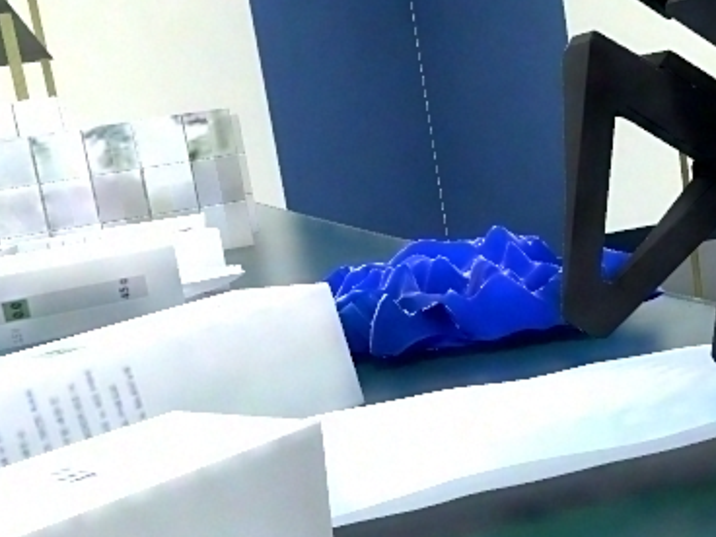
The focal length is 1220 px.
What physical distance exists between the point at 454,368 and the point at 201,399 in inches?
4.68

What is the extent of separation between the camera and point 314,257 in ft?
3.225

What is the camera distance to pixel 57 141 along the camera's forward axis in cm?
119.0

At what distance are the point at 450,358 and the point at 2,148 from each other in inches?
32.37

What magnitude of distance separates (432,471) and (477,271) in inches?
9.45

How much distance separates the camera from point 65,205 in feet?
3.921

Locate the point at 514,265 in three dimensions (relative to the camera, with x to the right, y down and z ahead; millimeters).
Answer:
(66, -1, 511)

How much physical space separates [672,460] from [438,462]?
6.4 centimetres

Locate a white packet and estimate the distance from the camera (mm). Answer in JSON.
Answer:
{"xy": [411, 440], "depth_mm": 260}

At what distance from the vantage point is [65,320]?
72.5 centimetres

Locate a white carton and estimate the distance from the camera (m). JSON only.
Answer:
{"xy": [141, 279], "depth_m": 0.740}

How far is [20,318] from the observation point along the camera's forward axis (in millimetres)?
716

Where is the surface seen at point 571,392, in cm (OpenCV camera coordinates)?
(4.8, 2.8, 27.3)

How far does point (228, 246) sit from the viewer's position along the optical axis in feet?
4.013

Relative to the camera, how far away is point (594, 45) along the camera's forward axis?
0.326 metres

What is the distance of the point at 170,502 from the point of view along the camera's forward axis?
0.592 ft
